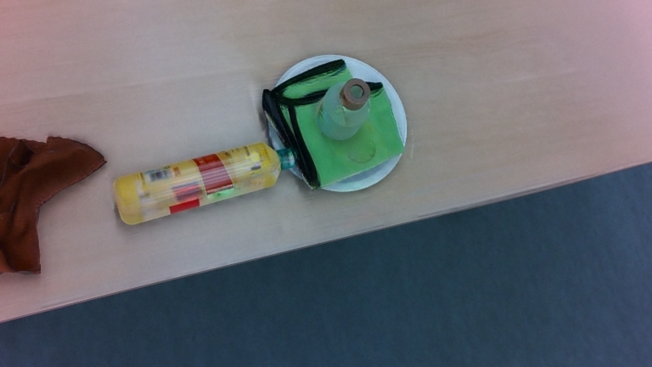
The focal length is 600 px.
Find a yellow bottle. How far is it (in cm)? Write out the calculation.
Pixel: (229, 168)
Edge pixels: (116, 203), (280, 161)
Span in the image = √((280 − 116)² + (203 − 161)²) = 169 px
Real span ≈ 20.7 cm
Depth = focal length × real span ÷ span in the image = 600 × 20.7 ÷ 169 = 73.5 cm
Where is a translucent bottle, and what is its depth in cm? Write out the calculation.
Pixel: (347, 124)
Edge pixels: (322, 98), (360, 126)
Span in the image = √((360 − 322)² + (126 − 98)²) = 47 px
Real span ≈ 6.3 cm
Depth = focal length × real span ÷ span in the image = 600 × 6.3 ÷ 47 = 80.4 cm
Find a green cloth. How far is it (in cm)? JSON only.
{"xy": [284, 115], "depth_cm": 82.9}
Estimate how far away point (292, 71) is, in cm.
85.6
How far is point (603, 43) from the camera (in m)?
1.015
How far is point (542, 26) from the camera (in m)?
0.995
